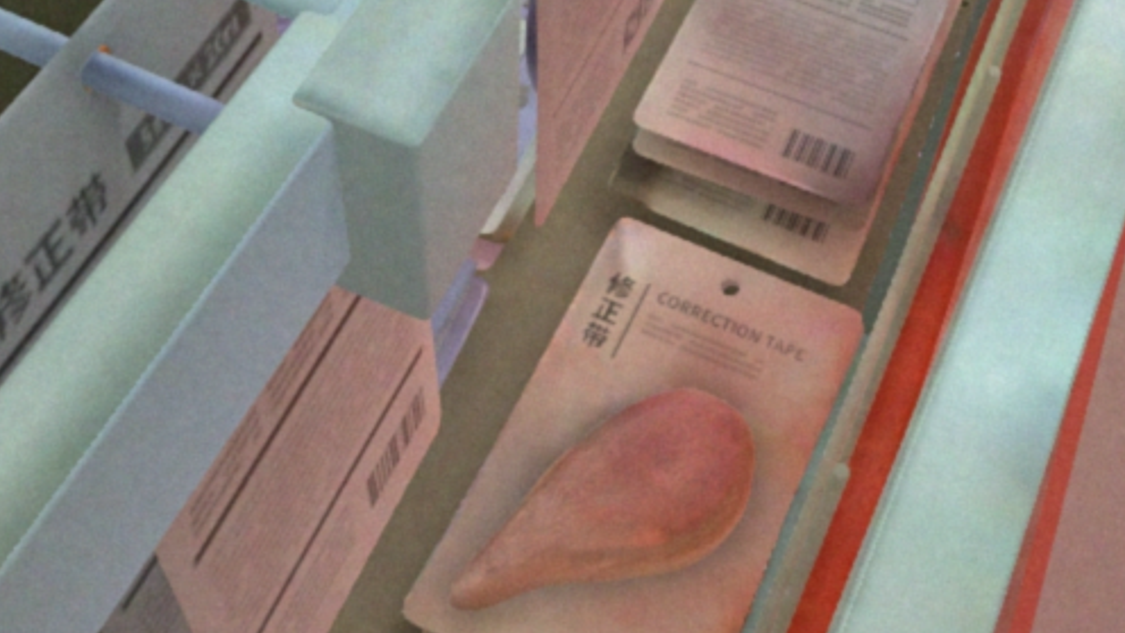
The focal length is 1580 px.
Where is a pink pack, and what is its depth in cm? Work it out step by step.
Position in the image: (615, 414)
Opposite edges: (510, 416), (779, 526)
Span in pixels = sqrt((779 - 510)^2 + (526 - 416)^2) = 291 px
Physical span ≈ 9.2 cm
Distance from the camera = focal length * physical span / span in pixels = 1580 * 9.2 / 291 = 50.0 cm
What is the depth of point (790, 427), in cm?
51.3
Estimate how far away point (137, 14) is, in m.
0.220
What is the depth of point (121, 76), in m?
0.212
